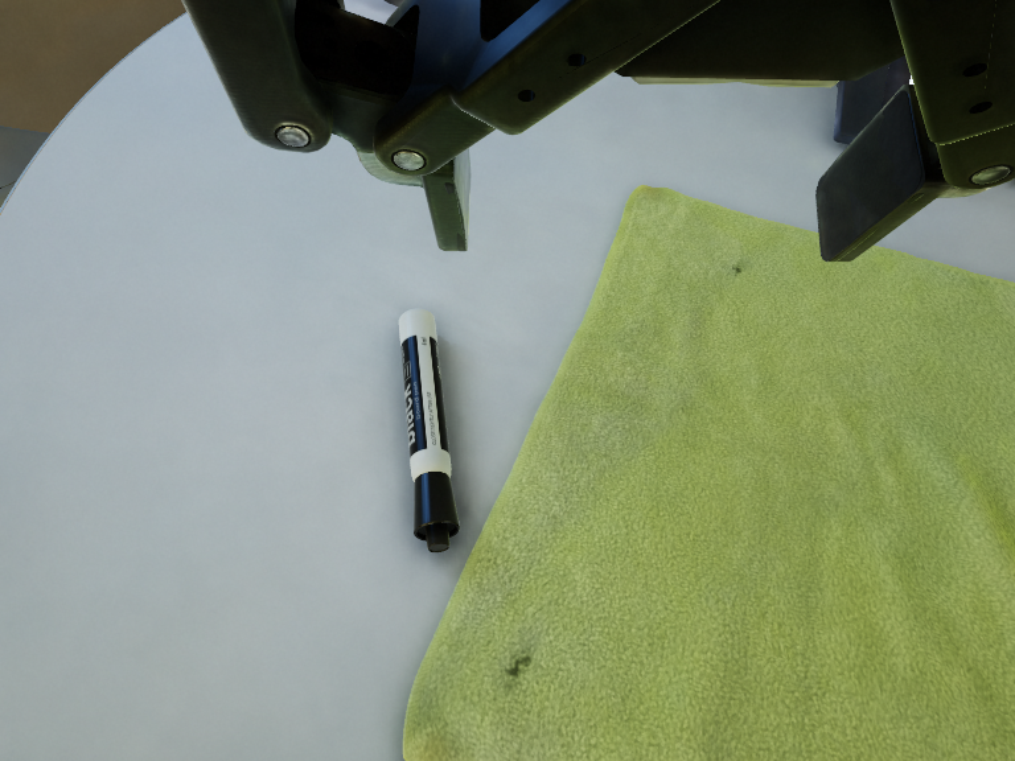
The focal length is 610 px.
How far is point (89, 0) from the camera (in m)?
1.20
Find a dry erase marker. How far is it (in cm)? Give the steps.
Position in the image: (424, 460)
Edges: (404, 396), (442, 392)
Size in the image = sqrt((442 - 404)^2 + (396 - 392)^2) = 38 px
Actual size: about 1.7 cm
Distance from the camera = focal length * actual size / size in the image = 610 * 1.7 / 38 = 27.3 cm
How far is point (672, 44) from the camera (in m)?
0.08
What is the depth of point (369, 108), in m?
0.10
